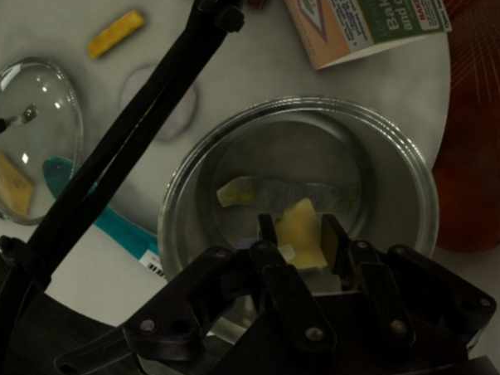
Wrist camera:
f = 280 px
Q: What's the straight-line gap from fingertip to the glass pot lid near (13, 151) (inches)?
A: 10 inches in a straight line.
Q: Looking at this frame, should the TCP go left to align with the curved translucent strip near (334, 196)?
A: no
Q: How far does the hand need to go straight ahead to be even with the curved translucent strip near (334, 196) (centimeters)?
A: I'd say 8 centimeters.
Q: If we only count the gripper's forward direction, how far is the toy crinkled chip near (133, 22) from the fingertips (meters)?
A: About 0.08 meters, forward only.
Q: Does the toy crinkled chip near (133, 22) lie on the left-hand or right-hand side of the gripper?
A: I'd say left.
